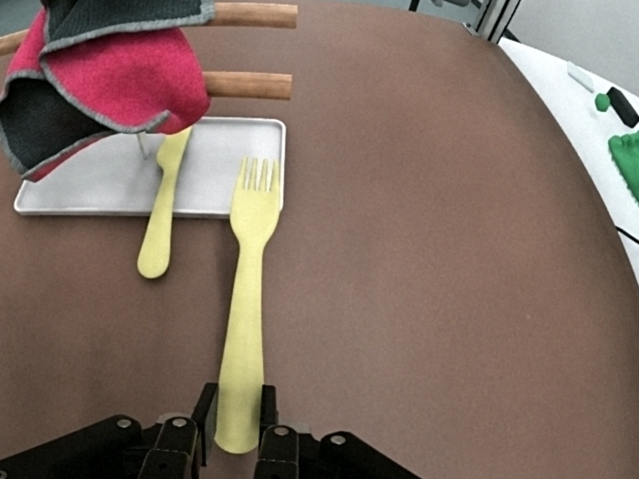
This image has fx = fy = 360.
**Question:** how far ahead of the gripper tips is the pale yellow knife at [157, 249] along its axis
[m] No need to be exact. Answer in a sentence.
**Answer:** The axial distance from the jaws to the pale yellow knife at [157, 249] is 0.09 meters.

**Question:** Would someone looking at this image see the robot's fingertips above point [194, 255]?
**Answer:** No.

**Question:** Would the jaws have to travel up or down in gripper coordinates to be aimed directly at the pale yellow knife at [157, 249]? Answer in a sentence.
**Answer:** To aim directly at the pale yellow knife at [157, 249], the end effector must shift, in its own frame, up.

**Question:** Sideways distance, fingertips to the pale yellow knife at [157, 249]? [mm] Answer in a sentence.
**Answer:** The left/right displacement of the pale yellow knife at [157, 249] relative to the tool tip is 64 millimeters left.

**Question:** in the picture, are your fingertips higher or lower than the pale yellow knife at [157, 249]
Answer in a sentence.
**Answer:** In the picture, the fingertips appear lower than the pale yellow knife at [157, 249].

